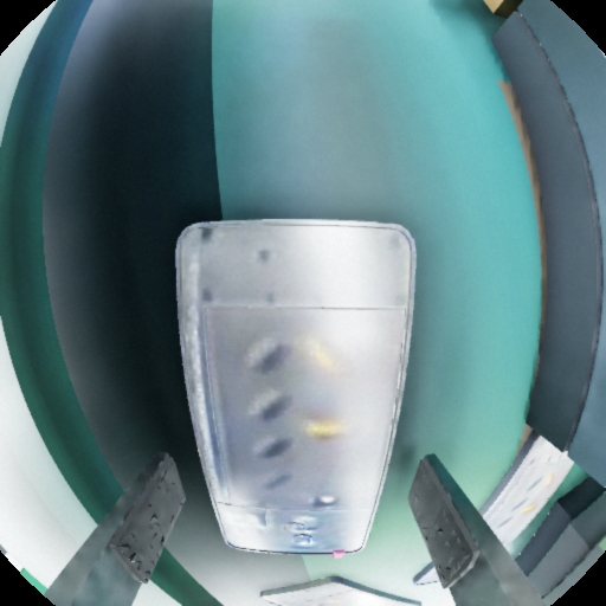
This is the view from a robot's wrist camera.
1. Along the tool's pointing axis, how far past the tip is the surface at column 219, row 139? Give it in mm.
16 millimeters
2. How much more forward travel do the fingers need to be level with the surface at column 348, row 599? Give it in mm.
11 millimeters
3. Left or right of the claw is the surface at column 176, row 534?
Left
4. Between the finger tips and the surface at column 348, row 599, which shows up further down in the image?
The surface at column 348, row 599
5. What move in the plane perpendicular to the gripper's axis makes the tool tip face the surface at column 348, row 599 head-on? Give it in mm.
Right by 38 millimeters, then down by 164 millimeters
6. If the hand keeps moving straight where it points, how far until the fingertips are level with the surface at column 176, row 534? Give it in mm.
19 millimeters
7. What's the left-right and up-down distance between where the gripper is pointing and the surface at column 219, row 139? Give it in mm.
Left by 26 millimeters, then up by 122 millimeters
